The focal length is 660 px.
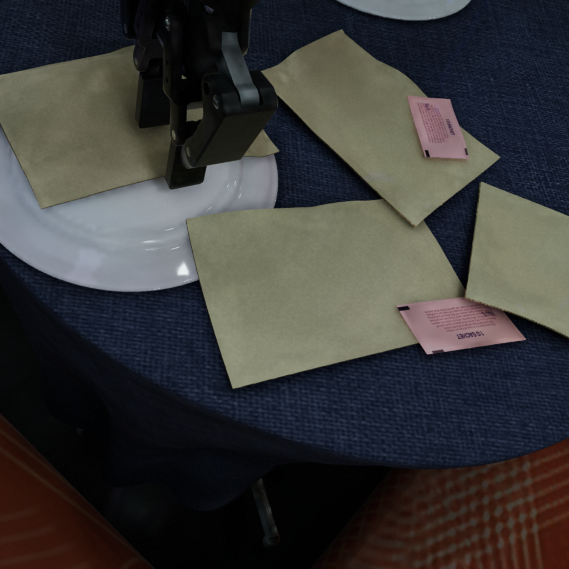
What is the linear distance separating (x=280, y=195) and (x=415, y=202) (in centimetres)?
9.2

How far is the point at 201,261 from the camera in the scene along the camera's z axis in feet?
1.257

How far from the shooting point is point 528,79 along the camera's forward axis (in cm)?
55.2

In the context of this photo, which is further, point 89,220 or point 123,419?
point 123,419

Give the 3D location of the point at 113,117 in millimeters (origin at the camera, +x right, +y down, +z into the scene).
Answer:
(-106, -103, 406)

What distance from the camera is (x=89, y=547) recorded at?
55.5 centimetres

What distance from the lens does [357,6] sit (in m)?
0.549

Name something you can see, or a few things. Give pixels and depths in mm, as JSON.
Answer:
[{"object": "beige paper", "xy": [322, 93], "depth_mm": 485}, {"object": "pink packet", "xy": [454, 316], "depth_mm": 402}]

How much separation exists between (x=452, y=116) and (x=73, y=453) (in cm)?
78.3

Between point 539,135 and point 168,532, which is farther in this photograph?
point 168,532

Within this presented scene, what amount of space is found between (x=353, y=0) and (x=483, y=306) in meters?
0.295

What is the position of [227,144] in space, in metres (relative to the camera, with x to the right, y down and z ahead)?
(-0.027, -0.066, 0.309)

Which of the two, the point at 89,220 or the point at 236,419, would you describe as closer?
the point at 236,419

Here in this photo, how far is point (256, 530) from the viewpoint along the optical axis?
1005 millimetres

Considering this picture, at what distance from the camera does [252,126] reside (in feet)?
0.983

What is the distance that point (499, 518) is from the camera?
63.3 centimetres

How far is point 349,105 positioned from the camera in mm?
485

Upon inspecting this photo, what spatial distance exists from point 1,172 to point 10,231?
0.136ft
